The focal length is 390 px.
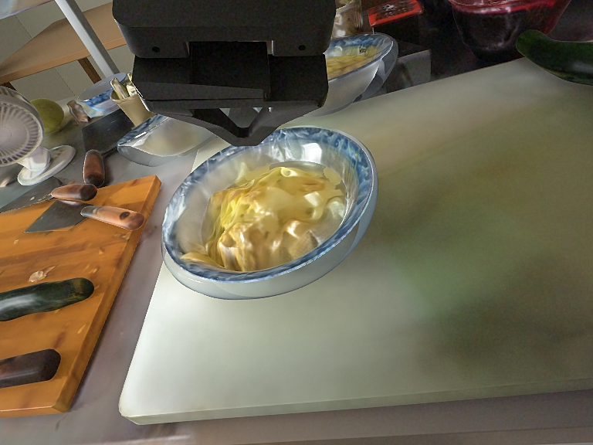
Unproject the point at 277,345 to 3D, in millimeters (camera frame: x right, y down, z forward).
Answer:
(-16, 105, 331)

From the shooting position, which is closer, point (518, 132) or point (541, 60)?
point (518, 132)

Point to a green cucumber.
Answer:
[577, 58]

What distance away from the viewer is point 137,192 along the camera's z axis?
0.57 meters

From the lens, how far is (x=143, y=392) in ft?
1.11

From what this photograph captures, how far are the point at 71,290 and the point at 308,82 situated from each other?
0.41m

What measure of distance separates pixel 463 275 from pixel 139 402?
0.966 ft

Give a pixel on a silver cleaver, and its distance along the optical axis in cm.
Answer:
(15, 367), 37.6 cm

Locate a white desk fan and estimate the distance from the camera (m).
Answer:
(35,161), 0.730 m

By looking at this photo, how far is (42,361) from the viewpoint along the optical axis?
14.75 inches

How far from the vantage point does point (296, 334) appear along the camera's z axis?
33.3cm

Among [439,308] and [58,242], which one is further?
[58,242]

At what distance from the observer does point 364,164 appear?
365 mm

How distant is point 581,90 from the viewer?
44.2 cm

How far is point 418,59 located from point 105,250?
0.49m

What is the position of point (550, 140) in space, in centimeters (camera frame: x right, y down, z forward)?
(26.2, -8.4, 40.3)

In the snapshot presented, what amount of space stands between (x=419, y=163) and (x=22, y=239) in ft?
1.86

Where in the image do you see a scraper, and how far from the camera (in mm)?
(62, 216), 580 mm

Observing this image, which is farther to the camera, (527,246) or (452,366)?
(527,246)

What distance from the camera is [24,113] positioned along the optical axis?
0.67m

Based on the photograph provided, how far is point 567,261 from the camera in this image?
0.31m
